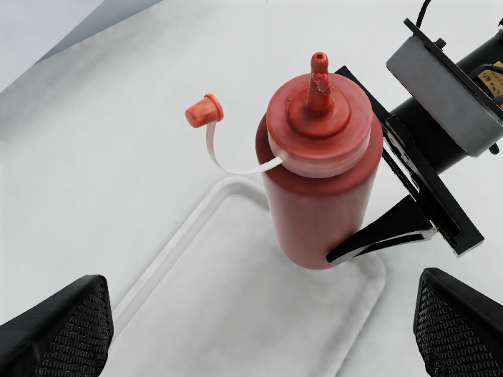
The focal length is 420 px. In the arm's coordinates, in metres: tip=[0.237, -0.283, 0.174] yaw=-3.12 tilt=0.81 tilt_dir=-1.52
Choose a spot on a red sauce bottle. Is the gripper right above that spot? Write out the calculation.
Red sauce bottle: pixel (305, 206)
Going straight down, the gripper lands at: (273, 370)
Error right in the picture ~ 0.020 m
Error up in the picture ~ 0.071 m
Picture right, in the arm's axes = (cos(yaw), sin(yaw)) = (cos(-3.12), sin(-3.12)) = (-1.000, -0.022)
Picture up, in the arm's axes = (-sin(yaw), cos(yaw)) = (0.022, -1.000)
Move = error right * picture right + error up * picture up = 0.020 * (-1.000, -0.022) + 0.071 * (0.022, -1.000) = (-0.018, -0.071) m
Target = tip + move = (0.237, -0.283) + (-0.018, -0.071) = (0.219, -0.354) m
Distance to move = sqrt((-0.018)**2 + (-0.071)**2) = 0.073 m
Lined up (within 0.02 m)? 0.073 >= 0.02, so no
